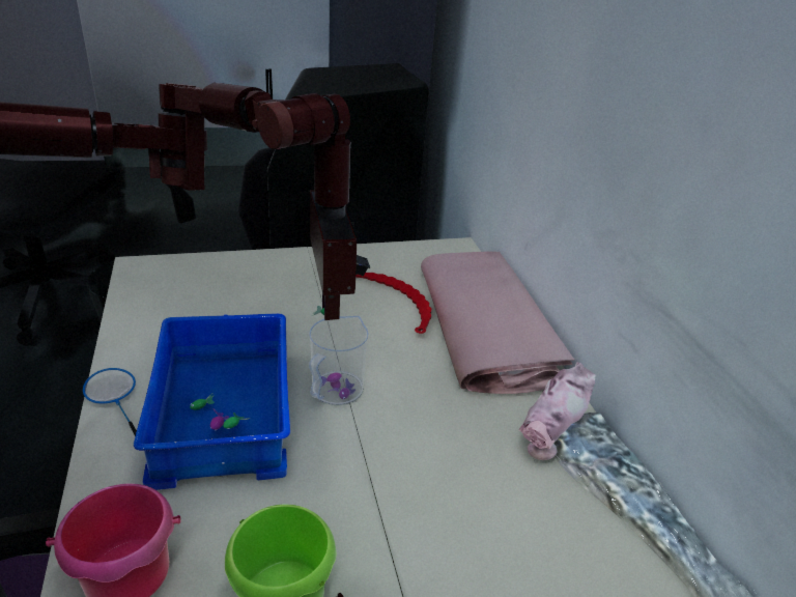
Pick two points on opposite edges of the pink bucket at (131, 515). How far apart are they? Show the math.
Actual size ≈ 13.4 cm
Edges: (82, 499), (160, 585)
Apparent size = √((160 - 82)² + (585 - 499)²) = 116 px
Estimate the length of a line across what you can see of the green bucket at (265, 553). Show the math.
Actual size ≈ 11.8 cm
Edges: (226, 550), (335, 550)
Apparent size = 335 - 226 = 109 px
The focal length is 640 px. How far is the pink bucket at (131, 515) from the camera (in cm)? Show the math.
Depth = focal length · actual size / apparent size = 640 · 13.4 / 116 = 73.9 cm
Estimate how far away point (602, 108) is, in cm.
101.1
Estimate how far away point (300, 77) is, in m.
2.00
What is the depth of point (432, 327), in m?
1.26
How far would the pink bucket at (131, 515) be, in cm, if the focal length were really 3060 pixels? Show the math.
Depth = focal length · actual size / apparent size = 3060 · 13.4 / 116 = 353.5 cm
